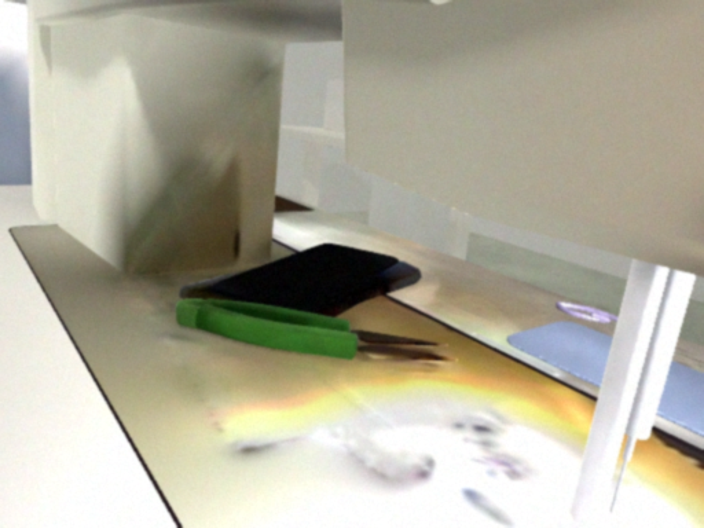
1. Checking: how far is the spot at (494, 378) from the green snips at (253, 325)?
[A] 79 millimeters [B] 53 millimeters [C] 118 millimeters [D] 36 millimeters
C
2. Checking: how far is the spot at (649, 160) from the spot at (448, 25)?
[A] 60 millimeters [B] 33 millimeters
A
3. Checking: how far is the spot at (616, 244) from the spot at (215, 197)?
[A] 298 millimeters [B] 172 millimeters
A
